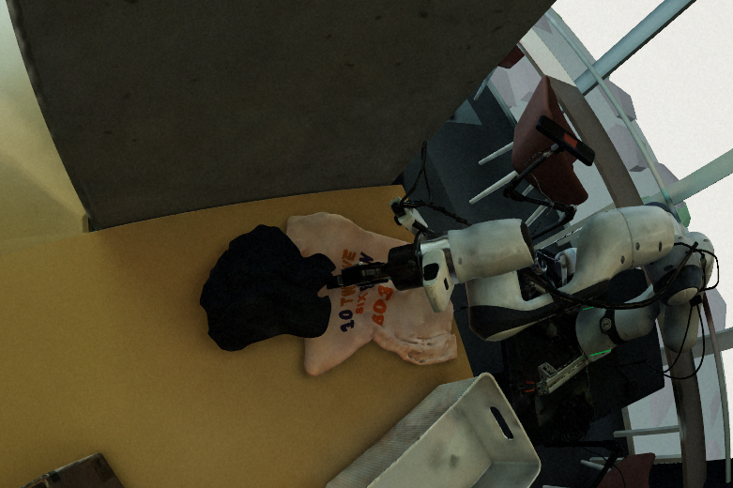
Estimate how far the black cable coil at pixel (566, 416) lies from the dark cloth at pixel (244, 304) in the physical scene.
95.5 centimetres.
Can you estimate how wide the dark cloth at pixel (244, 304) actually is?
23.6 centimetres.
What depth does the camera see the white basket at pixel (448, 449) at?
75.5 centimetres.
